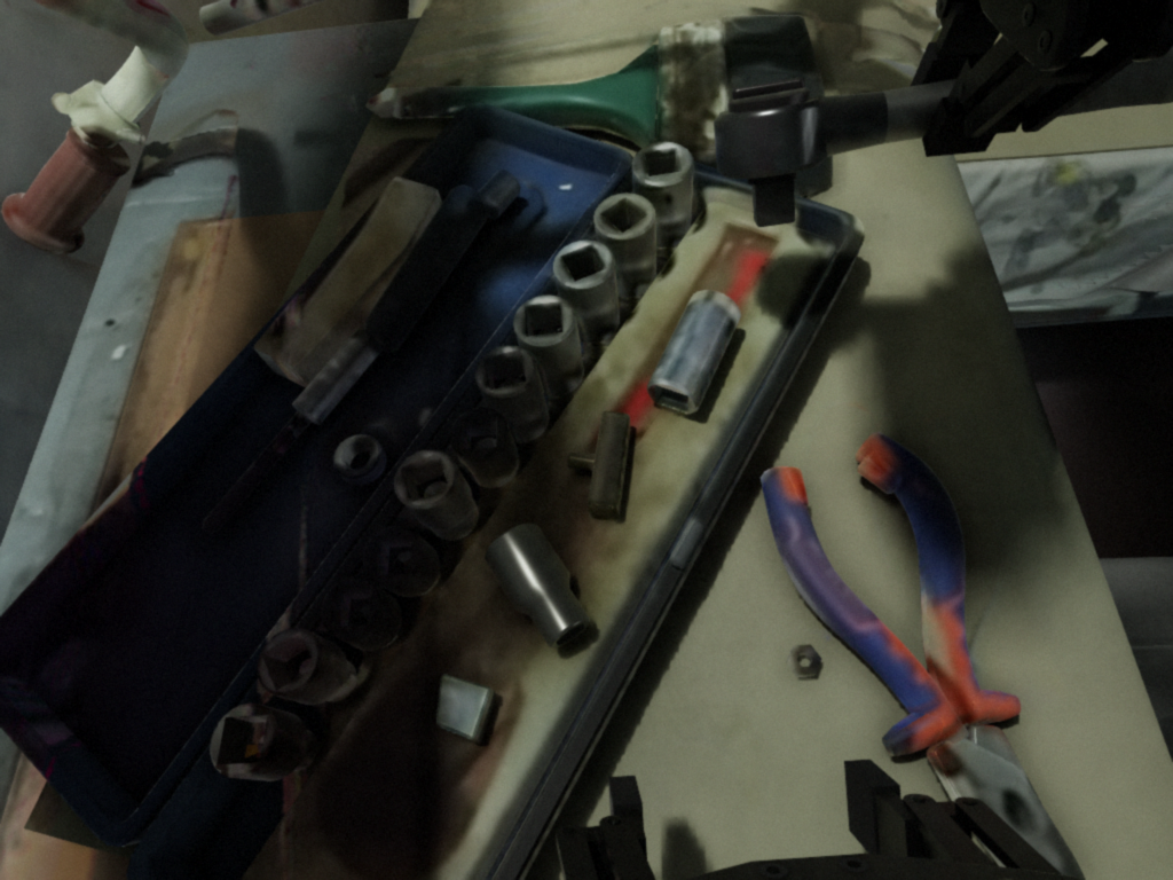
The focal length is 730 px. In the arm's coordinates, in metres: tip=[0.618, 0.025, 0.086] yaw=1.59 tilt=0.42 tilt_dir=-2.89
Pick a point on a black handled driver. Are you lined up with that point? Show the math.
Black handled driver: at (324, 391)
Going straight down, the gripper lands at: (727, 805)
Gap right in the image ≈ -0.139 m
Gap up in the image ≈ 0.157 m
Image right, in the arm's axes = (cos(yaw), sin(yaw)) = (cos(1.59), sin(1.59)) = (-0.019, 1.000)
Image up, in the arm's axes = (-sin(yaw), cos(yaw)) = (-1.000, -0.019)
Move = gap right · image right + gap up · image up = -0.139 · (-0.019, 1.000) + 0.157 · (-1.000, -0.019) = (-0.154, -0.142) m
Target = tip + move = (0.618, 0.025) + (-0.154, -0.142) = (0.464, -0.117) m
Distance to move = √((-0.154)² + (-0.142)²) = 0.209 m
Lined up (within 0.02 m)? 0.209 ≥ 0.02, so no
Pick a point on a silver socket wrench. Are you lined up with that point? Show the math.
Silver socket wrench: at (748, 144)
Going straight down, the gripper lands at: (727, 805)
Gap right in the image ≈ 0.025 m
Gap up in the image ≈ 0.177 m
Image right, in the arm's axes = (cos(yaw), sin(yaw)) = (cos(1.59), sin(1.59)) = (-0.019, 1.000)
Image up, in the arm's axes = (-sin(yaw), cos(yaw)) = (-1.000, -0.019)
Move = gap right · image right + gap up · image up = 0.025 · (-0.019, 1.000) + 0.177 · (-1.000, -0.019) = (-0.177, 0.022) m
Target = tip + move = (0.618, 0.025) + (-0.177, 0.022) = (0.441, 0.047) m
Distance to move = √((-0.177)² + 0.022²) = 0.178 m
Lined up (within 0.02 m)? 0.178 ≥ 0.02, so no
